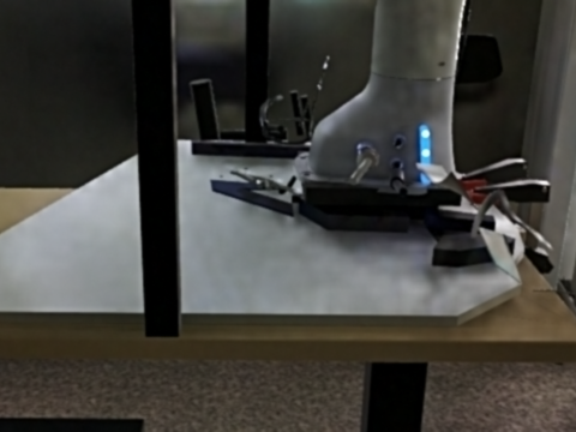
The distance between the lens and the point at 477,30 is 2.73 metres.
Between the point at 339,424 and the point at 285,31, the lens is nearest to the point at 339,424.
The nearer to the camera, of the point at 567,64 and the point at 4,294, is the point at 4,294.
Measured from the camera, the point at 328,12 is 2.74 metres away.
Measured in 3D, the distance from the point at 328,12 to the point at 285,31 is 0.16 metres.
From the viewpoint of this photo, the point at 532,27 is 2.72 metres away.
